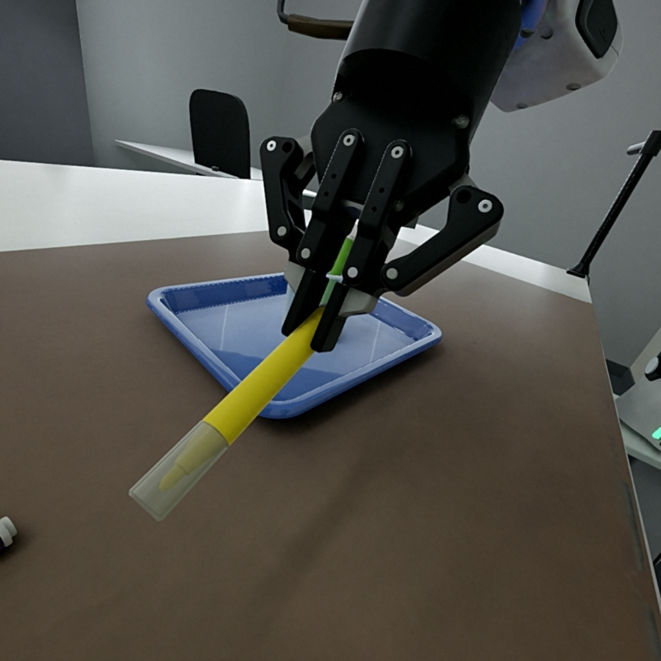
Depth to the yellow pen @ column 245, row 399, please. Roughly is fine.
15 cm.
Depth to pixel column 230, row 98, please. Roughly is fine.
169 cm.
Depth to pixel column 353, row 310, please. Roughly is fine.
17 cm.
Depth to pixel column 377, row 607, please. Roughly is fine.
19 cm.
